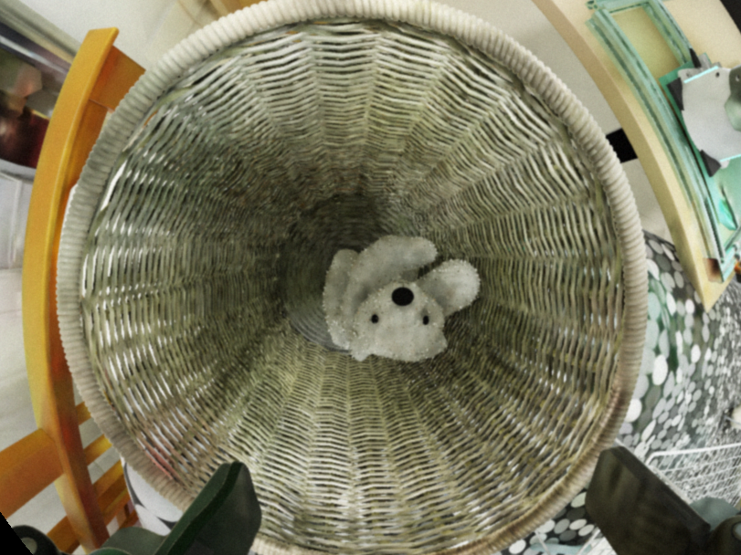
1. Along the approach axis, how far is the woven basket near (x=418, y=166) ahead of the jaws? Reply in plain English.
Estimated 18.1 centimetres.
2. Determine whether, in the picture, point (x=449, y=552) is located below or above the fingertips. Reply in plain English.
In the picture, point (x=449, y=552) is below the fingertips.
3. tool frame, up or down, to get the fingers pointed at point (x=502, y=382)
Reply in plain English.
For pointing at point (x=502, y=382), the required vertical shift in gripper coordinates is down.
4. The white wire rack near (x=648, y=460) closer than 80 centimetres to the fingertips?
yes
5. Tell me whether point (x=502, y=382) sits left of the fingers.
no
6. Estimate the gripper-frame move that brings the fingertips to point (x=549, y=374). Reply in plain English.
The hand-frame displacement from the fingertips to point (x=549, y=374) is 9.0 centimetres to the right, 2.1 centimetres down and 11.1 centimetres forward.
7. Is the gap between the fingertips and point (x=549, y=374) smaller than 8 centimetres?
no
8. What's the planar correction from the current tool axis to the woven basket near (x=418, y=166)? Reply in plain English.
Go 0.9 centimetres to the right and 12.5 centimetres up.
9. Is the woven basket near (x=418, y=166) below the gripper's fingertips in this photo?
No.
